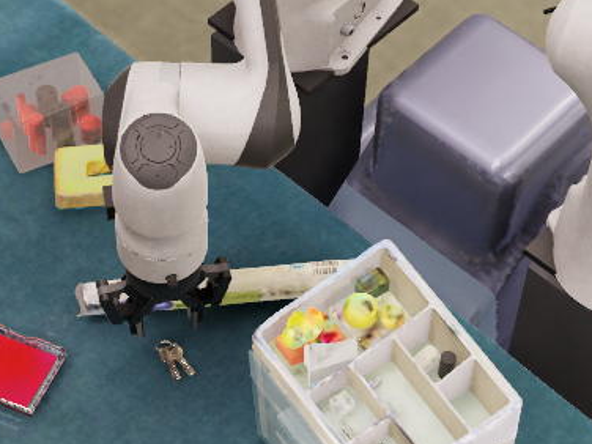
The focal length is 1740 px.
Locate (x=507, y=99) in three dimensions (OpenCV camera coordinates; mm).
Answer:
(250, -144, 2050)

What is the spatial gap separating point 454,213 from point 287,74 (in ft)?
1.710

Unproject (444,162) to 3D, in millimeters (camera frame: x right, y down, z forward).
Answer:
(174, -69, 2037)

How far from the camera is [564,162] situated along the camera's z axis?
6.838 ft

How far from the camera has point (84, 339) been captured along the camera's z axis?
1870 mm

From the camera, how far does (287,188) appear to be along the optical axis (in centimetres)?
200.0

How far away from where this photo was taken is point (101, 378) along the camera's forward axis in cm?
184.1

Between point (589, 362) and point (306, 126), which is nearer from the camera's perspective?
point (589, 362)

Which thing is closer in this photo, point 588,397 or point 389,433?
point 389,433

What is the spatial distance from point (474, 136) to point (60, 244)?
49.2cm

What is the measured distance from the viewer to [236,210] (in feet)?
6.493

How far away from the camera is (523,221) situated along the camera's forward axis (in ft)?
6.865

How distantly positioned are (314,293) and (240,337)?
25.5 centimetres

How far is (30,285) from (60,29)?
38.3 cm

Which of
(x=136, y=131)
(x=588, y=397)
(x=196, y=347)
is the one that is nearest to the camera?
(x=136, y=131)

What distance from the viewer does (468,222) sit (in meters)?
2.080

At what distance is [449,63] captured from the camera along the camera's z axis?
208.2cm
